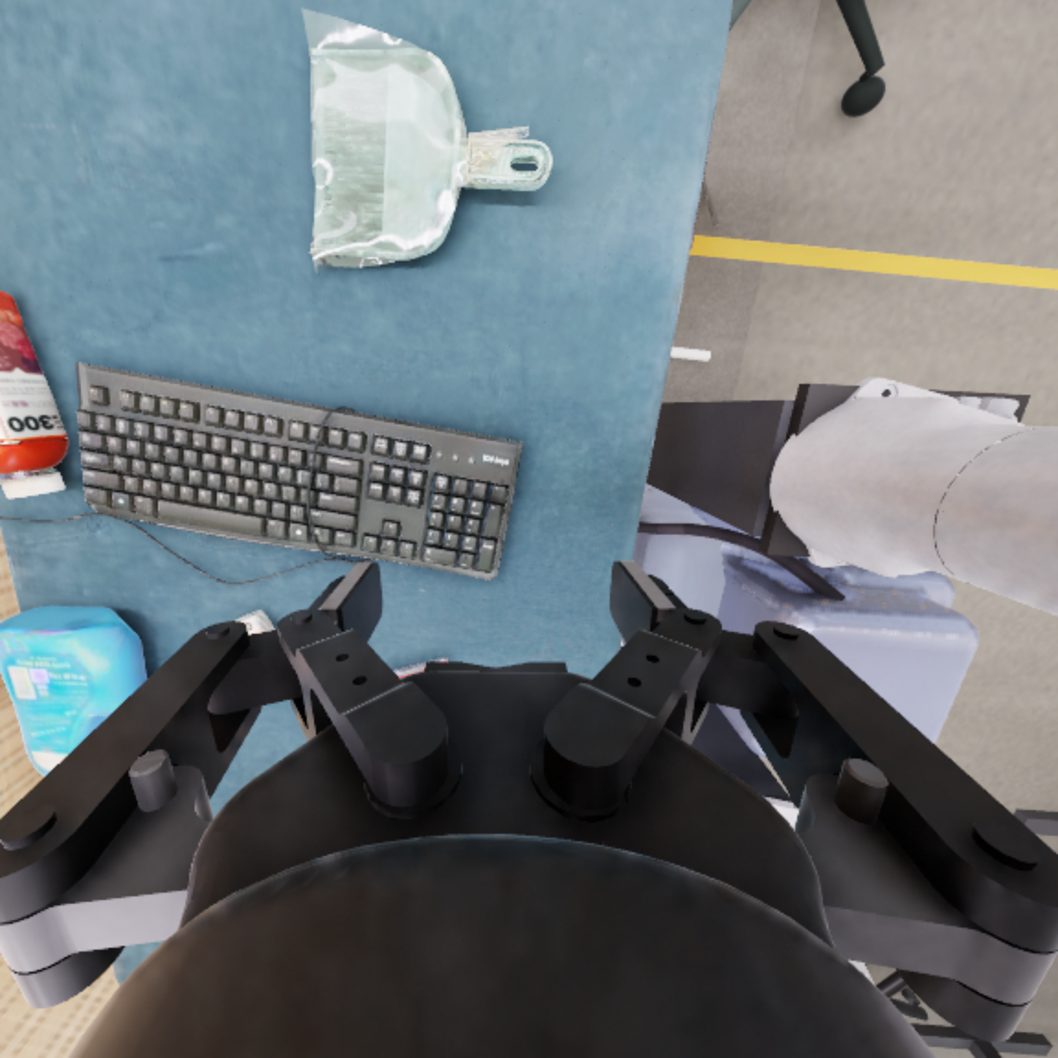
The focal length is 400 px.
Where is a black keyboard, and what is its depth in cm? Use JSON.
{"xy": [212, 474], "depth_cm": 40.4}
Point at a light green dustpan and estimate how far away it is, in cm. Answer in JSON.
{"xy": [397, 131], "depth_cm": 31.7}
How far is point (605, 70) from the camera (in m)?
0.329
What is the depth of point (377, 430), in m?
0.392
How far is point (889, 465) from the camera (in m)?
0.304
